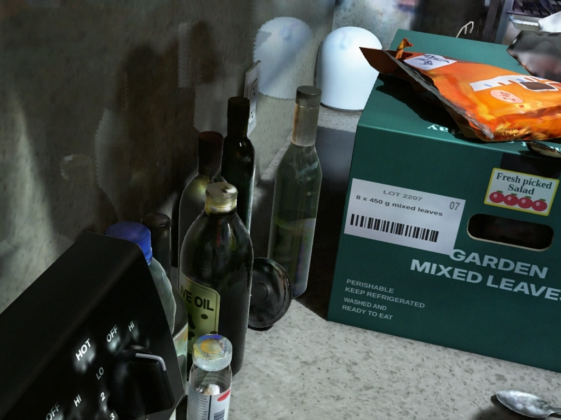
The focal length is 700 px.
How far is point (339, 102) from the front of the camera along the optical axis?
5.424ft

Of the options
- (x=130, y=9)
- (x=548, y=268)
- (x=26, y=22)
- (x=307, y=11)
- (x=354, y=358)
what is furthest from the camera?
(x=307, y=11)

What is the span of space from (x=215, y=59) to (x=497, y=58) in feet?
1.57

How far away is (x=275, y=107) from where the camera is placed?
1.34m

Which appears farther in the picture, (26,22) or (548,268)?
(548,268)

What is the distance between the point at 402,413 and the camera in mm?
831

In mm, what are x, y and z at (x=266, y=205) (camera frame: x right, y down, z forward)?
(-25, -8, 1239)

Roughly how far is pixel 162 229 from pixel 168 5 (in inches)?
9.30

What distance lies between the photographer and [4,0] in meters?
0.46

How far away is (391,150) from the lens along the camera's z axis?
2.719 ft

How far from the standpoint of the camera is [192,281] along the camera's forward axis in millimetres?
770

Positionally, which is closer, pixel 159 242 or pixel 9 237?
pixel 9 237

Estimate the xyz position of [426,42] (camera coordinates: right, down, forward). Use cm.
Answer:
(24.4, -28.0, 116.4)

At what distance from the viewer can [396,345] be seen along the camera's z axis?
93.7cm

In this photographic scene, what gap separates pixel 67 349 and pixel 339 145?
1137mm

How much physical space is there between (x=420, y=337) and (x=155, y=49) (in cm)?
51.6

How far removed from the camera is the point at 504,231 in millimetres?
876
